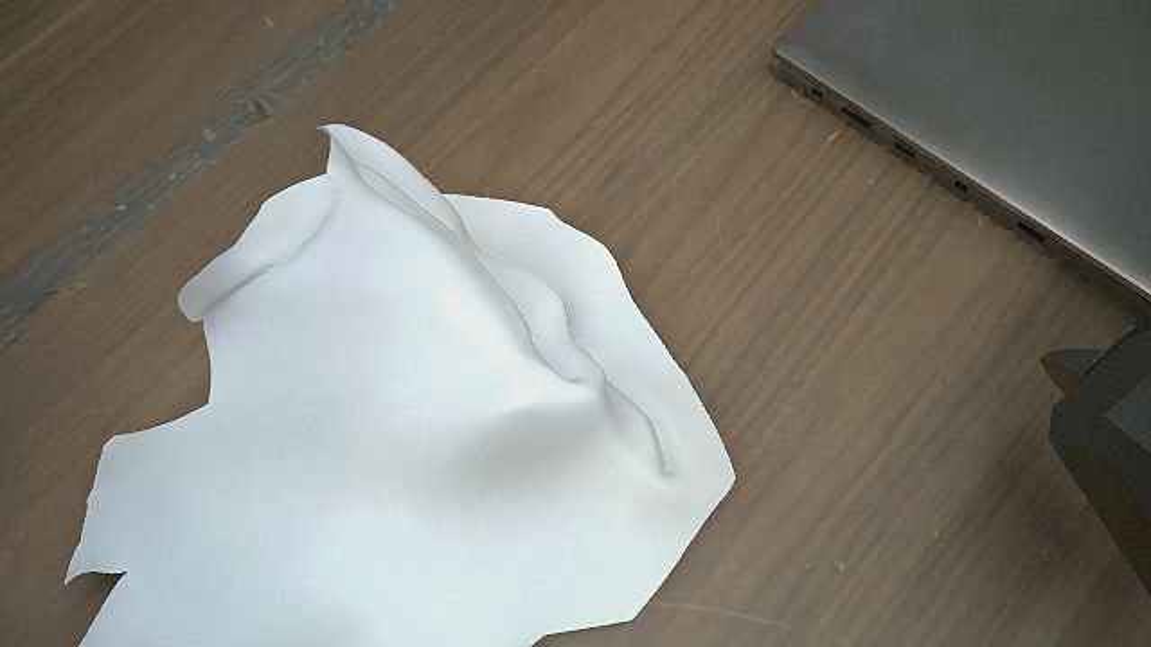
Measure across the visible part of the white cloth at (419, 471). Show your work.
Real size ≈ 15.8 cm
Edge pixels: (210, 384), (666, 575)
Size in pixels = √((666 - 210)² + (575 - 384)²) = 494 px
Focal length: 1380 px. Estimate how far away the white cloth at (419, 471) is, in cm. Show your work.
Depth = focal length · real size / size in pixels = 1380 · 15.8 / 494 = 44.1 cm
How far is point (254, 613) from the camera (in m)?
0.422
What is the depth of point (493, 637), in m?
0.426
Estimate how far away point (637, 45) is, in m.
0.567
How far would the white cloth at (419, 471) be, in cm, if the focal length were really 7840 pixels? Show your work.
Depth = focal length · real size / size in pixels = 7840 · 15.8 / 494 = 250.8 cm
